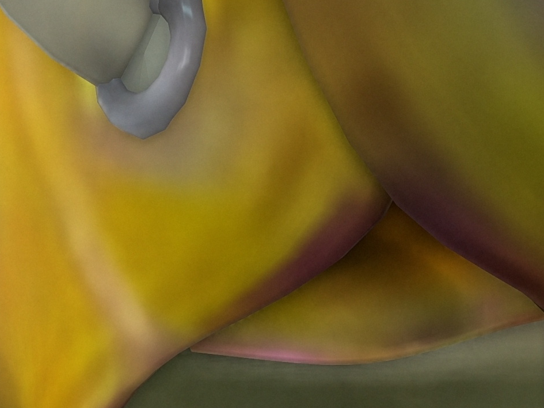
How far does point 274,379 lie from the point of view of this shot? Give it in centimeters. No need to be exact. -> Around 7 cm
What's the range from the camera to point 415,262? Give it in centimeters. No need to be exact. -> Around 5 cm
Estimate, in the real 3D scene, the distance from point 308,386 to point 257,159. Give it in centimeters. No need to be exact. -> Around 5 cm
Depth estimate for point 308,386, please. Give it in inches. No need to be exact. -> Around 3 in
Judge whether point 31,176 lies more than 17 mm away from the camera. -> Yes
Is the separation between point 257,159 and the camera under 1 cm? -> No
